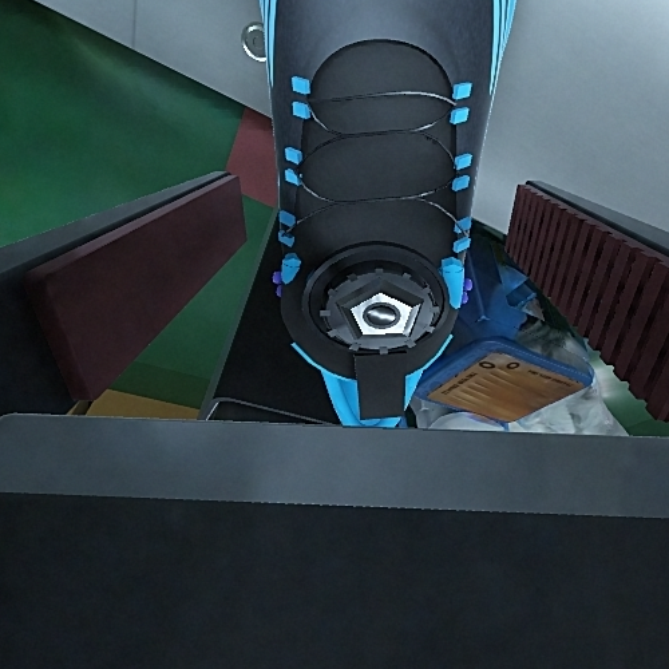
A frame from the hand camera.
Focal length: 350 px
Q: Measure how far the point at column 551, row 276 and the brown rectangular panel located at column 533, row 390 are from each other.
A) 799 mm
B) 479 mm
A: A
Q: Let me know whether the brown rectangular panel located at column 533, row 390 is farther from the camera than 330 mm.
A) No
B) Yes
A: B
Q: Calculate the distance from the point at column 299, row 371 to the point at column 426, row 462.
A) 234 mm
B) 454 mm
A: B
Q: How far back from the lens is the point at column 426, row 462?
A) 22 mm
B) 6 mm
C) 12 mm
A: A
